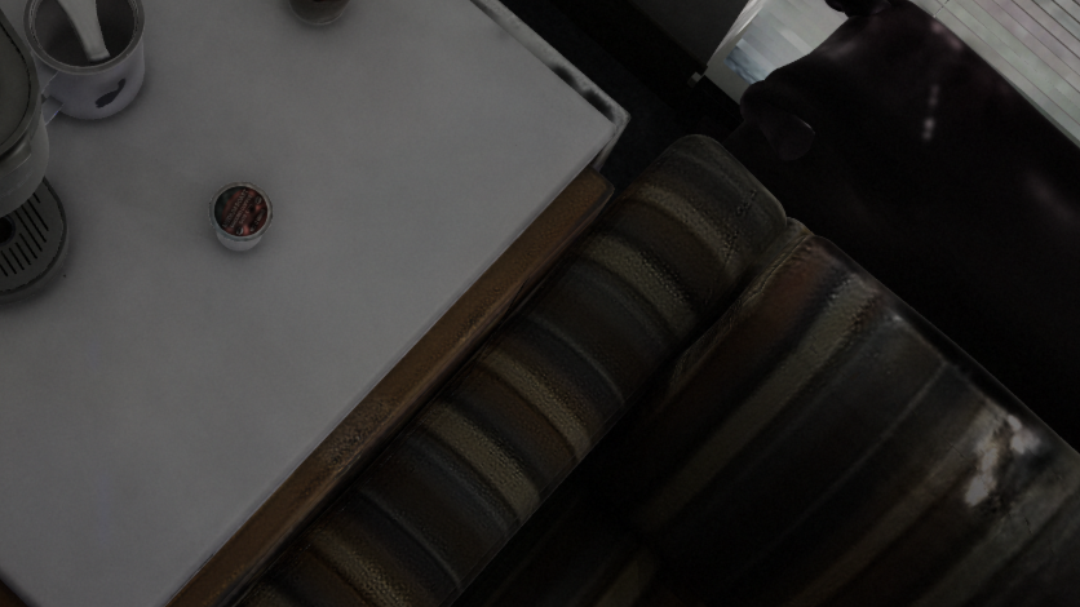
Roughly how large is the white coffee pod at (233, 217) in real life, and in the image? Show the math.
True size ≈ 5.0 cm
Edge pixels: (213, 228), (269, 200)
Size in pixels = √((269 - 213)² + (228 - 200)²) = 63 px
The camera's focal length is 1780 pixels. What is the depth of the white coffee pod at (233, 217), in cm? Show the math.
Distance = focal length × true size / size in pixels = 1780 × 5.0 / 63 = 141.3 cm
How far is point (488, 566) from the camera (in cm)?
163.7
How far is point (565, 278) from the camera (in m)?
1.520
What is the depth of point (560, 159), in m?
1.488
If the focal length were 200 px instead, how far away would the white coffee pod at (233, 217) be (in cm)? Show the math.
Distance = focal length × true size / size in pixels = 200 × 5.0 / 63 = 15.9 cm
